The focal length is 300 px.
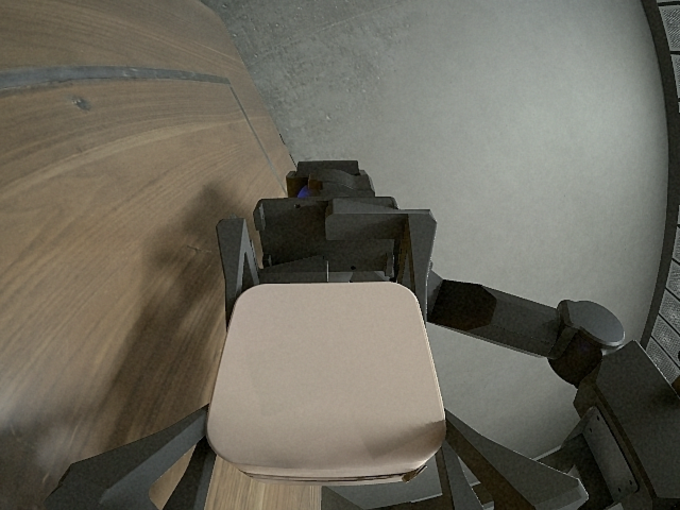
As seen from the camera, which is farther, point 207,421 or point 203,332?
point 203,332

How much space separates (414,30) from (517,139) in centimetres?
44.7

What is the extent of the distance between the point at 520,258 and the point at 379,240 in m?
0.96

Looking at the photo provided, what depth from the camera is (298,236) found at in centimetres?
22.5

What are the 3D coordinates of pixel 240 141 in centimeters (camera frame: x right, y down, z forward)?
(-16.9, -19.2, 47.5)

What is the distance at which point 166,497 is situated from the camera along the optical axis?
0.12m

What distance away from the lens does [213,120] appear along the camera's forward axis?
1.288 ft

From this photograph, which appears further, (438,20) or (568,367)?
(438,20)

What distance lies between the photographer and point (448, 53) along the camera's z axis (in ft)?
2.22

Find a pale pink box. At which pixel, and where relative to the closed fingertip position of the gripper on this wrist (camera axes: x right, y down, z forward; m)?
[356, 395], offset (0.013, -0.016, -0.006)

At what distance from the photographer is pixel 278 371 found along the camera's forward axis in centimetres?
12.2

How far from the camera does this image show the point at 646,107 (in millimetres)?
667

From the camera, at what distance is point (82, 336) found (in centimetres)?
12.2

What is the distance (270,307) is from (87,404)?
0.12 metres

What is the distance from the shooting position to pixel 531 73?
0.68 metres

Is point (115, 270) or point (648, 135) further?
point (648, 135)

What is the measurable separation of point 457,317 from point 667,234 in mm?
1508

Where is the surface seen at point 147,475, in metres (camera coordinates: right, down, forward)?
(-0.057, 0.066, 0.061)
